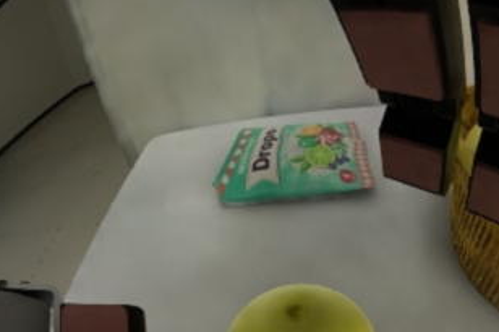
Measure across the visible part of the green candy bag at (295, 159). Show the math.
Real size ~ 15.0 cm
Edges: (221, 167), (367, 153)
Size in pixels = sqrt((367 - 221)**2 + (167 - 153)**2) = 147 px
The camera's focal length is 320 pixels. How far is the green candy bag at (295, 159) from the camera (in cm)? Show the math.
Depth = focal length * real size / size in pixels = 320 * 15.0 / 147 = 32.7 cm
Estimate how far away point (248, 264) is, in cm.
24.3
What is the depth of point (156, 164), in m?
0.399
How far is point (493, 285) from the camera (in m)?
0.155
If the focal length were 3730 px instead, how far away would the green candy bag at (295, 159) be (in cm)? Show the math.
Depth = focal length * real size / size in pixels = 3730 * 15.0 / 147 = 380.6 cm
